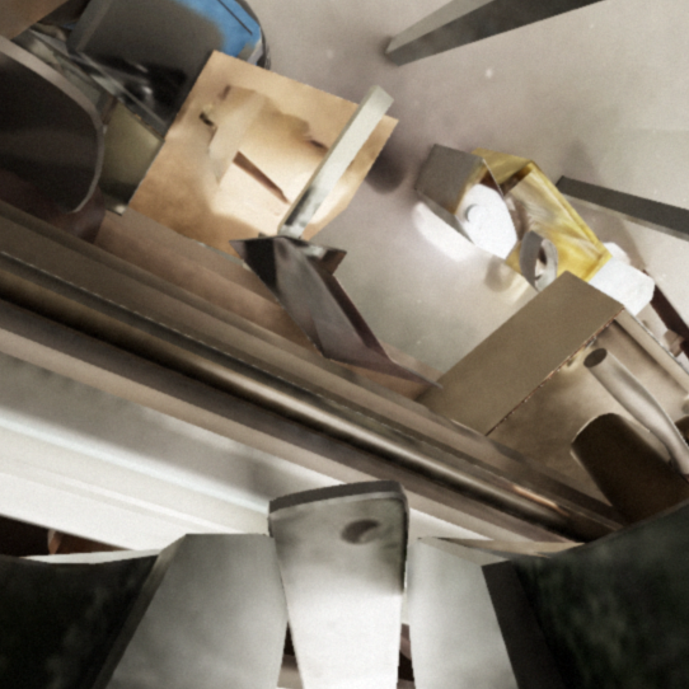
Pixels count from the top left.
<question>Along the viewing direction, how far away is the flat steel bar at (352,587) in centimetres?</question>
<answer>The depth is 8.3 cm.</answer>
<question>what's the real distance the lathe carriage at (657,460) to the flat steel bar at (352,587)
Measure in centimetres.</question>
<answer>22.8 cm or so.</answer>
<question>What's the range from the camera to the grey canister at (457,179) in centimetres?</question>
<answer>Maybe 94.4 cm.</answer>
<question>Which one is closer to the lens, the spot at (376,468) or the lathe carriage at (657,460), in this image?</question>
<answer>The spot at (376,468) is in front.</answer>
<question>How far is the spot at (389,599) located from the grey canister at (457,179) in centimetres?</question>
<answer>roughly 96.7 cm</answer>
<question>Can you see whether the spot at (389,599) or the spot at (549,299) is farther from the camera?</question>
<answer>The spot at (549,299) is farther.</answer>
<question>Give me the depth of the spot at (162,521). Measure in centimetres.</question>
<answer>The camera is 14.0 cm from the spot at (162,521).</answer>
<question>is the spot at (300,186) more distant from the lens than the spot at (266,479)
Write 1 for yes and 0 for no.</question>
<answer>1</answer>
